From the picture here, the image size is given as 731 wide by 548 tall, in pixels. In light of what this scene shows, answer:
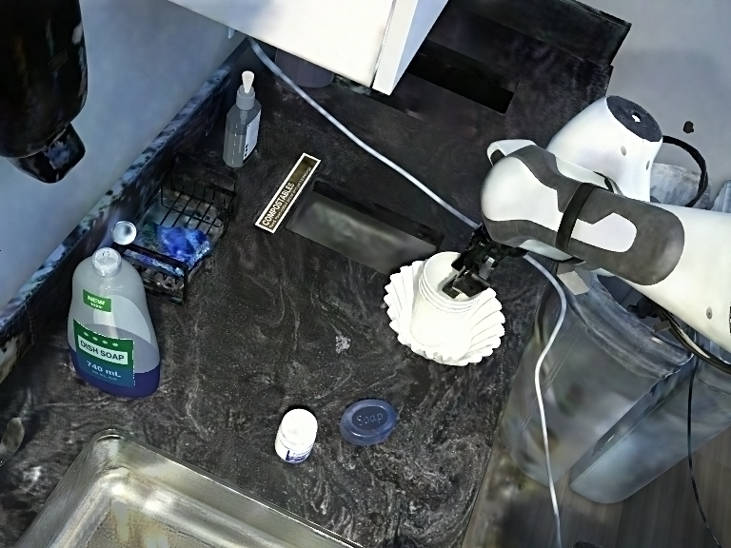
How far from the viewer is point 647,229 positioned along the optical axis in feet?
2.011

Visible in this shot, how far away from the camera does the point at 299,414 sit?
99.2cm

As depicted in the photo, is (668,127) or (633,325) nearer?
(633,325)

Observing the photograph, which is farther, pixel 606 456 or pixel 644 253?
pixel 606 456

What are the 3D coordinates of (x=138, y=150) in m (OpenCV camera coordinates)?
(-0.326, -0.177, 1.146)

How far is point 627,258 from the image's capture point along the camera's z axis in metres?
0.623

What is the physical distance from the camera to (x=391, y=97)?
4.874 feet

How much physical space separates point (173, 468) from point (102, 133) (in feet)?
1.434

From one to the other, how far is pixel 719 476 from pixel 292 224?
1.422m

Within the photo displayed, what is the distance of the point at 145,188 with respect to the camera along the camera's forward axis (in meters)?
1.175

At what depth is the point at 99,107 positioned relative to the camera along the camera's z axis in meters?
0.980

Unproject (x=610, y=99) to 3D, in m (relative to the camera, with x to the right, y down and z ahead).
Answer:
(0.249, -0.177, 0.809)

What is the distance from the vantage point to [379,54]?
2.507 ft

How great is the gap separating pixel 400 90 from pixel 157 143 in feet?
1.714

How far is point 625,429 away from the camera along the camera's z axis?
5.717 feet

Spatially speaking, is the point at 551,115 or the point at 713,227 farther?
the point at 551,115

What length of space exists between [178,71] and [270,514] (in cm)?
63.5
